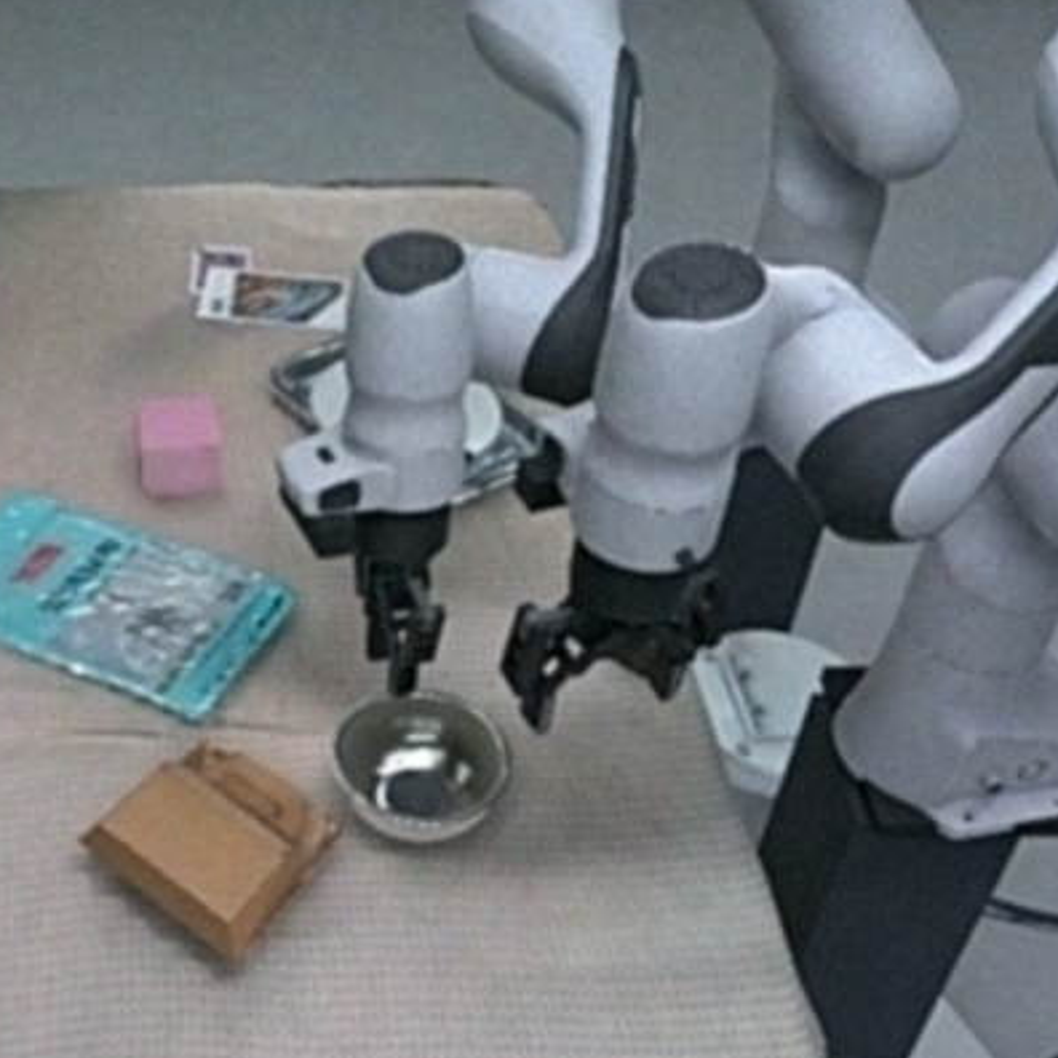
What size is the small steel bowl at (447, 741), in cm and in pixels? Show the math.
Real span ~ 13.2 cm
Edge pixels: (360, 701), (478, 818)
Span in pixels = sqrt((478 - 360)**2 + (818 - 701)**2) = 166 px
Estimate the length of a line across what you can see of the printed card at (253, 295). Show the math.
Real span ~ 14.7 cm
Edge pixels: (203, 290), (344, 305)
Span in pixels = sqrt((344 - 203)**2 + (305 - 290)**2) = 142 px
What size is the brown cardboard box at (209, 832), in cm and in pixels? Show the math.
Real span ~ 13.4 cm
Edge pixels: (144, 780), (290, 896)
Span in pixels = sqrt((290 - 144)**2 + (896 - 780)**2) = 186 px
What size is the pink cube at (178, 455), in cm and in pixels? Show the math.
Real span ~ 8.9 cm
Edge pixels: (176, 398), (180, 494)
Span in pixels = sqrt((180 - 176)**2 + (494 - 398)**2) = 96 px
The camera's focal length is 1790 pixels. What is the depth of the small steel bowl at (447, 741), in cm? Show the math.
Distance = focal length * real span / span in pixels = 1790 * 13.2 / 166 = 142.3 cm
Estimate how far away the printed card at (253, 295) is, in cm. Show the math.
Distance = focal length * real span / span in pixels = 1790 * 14.7 / 142 = 185.3 cm
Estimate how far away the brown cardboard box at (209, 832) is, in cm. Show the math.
Distance = focal length * real span / span in pixels = 1790 * 13.4 / 186 = 129.0 cm
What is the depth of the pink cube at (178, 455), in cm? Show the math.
Distance = focal length * real span / span in pixels = 1790 * 8.9 / 96 = 165.9 cm
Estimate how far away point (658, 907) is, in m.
1.323
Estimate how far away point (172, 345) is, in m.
1.797
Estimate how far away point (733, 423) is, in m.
0.969
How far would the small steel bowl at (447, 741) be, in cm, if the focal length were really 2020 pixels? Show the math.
Distance = focal length * real span / span in pixels = 2020 * 13.2 / 166 = 160.6 cm
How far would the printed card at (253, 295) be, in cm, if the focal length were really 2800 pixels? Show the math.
Distance = focal length * real span / span in pixels = 2800 * 14.7 / 142 = 289.9 cm
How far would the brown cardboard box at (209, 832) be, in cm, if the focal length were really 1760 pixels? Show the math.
Distance = focal length * real span / span in pixels = 1760 * 13.4 / 186 = 126.8 cm
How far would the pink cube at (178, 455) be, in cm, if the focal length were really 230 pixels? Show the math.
Distance = focal length * real span / span in pixels = 230 * 8.9 / 96 = 21.3 cm
